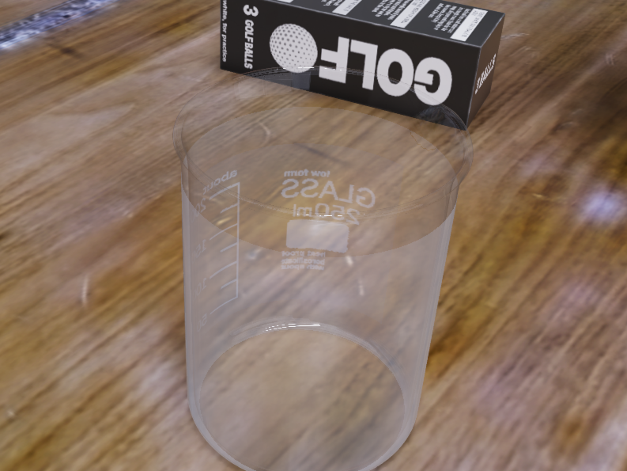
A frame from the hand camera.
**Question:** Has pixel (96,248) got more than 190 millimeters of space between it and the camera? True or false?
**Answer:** True.

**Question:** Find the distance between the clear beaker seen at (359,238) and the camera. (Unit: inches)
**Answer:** 8.1 inches.

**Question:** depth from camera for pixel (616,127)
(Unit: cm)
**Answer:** 43.7 centimeters.

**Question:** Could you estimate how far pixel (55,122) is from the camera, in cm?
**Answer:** 41.1 centimeters.

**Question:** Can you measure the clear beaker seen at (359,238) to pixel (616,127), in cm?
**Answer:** 27.2 centimeters.

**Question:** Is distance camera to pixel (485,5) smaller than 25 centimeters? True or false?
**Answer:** False.

